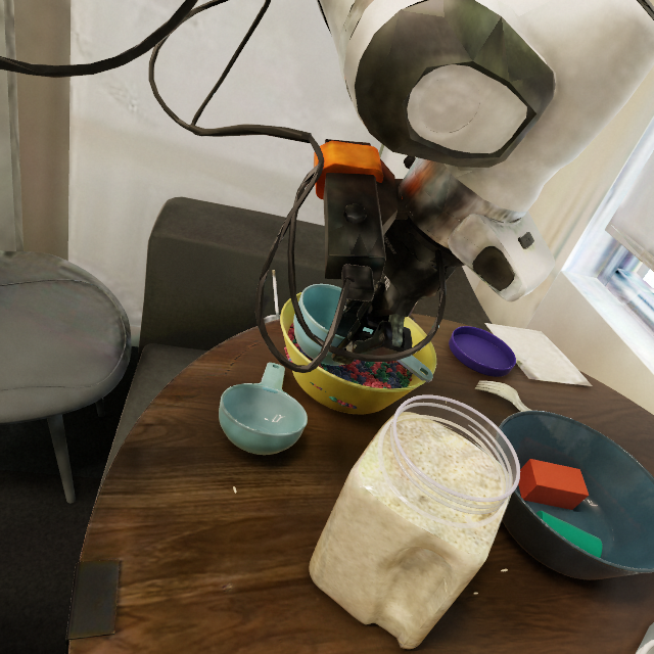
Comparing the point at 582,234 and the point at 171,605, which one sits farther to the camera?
the point at 582,234

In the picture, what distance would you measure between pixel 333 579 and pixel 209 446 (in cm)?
16.5

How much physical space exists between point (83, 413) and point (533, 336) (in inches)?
60.80

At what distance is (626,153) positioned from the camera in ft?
4.943

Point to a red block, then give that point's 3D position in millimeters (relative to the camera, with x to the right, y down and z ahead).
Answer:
(536, 477), at (205, 147, 523)

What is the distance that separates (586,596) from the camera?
469mm

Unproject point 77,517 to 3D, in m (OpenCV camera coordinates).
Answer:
(-0.709, 0.541, 1.524)

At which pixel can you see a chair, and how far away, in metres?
(66, 340), 1.454 metres

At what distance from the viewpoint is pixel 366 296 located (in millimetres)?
334

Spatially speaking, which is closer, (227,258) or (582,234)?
(227,258)

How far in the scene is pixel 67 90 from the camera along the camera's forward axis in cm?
160.7

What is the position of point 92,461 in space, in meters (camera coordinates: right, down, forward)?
(-0.736, 0.422, 1.685)

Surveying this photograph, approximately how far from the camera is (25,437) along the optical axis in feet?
5.530

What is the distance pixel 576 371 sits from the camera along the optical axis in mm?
778

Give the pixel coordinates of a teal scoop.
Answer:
(279,421)

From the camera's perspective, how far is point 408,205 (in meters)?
0.390

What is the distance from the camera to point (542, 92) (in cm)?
28.8

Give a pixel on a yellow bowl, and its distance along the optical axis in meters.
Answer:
[325,380], 0.519 meters

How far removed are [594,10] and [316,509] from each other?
15.65 inches

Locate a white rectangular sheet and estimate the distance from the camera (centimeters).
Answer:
[523, 341], 81.1 centimeters

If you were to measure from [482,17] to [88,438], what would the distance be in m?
1.789
